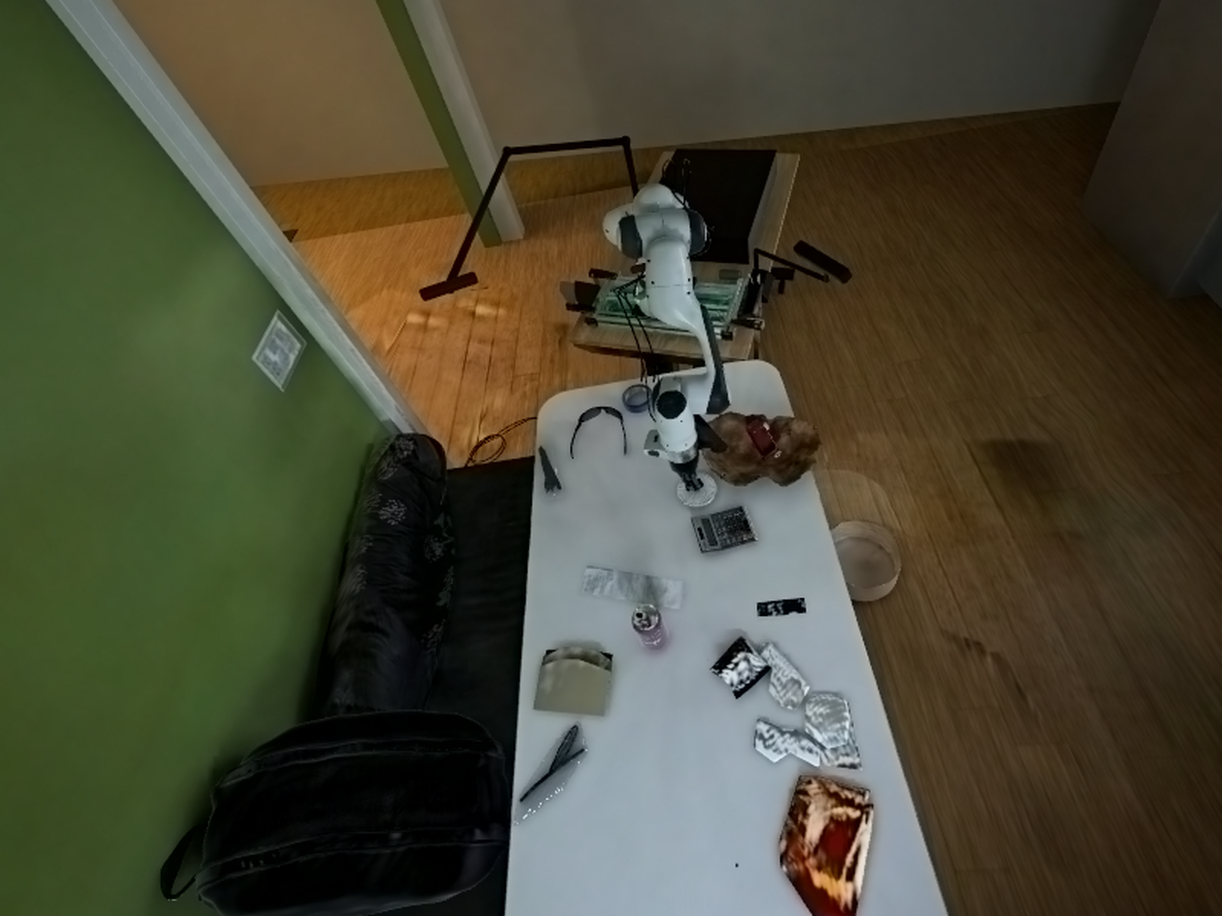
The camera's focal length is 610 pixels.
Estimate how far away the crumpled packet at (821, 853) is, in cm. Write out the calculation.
True size ≈ 14.4 cm
Endpoints: (780, 846), (865, 862)
Size in the image = √((865 - 780)² + (862 - 846)²) = 86 px
Depth = focal length × true size / size in the image = 610 × 14.4 / 86 = 102.1 cm
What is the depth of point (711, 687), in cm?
130.5
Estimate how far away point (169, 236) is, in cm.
130.8
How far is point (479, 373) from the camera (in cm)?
310.4
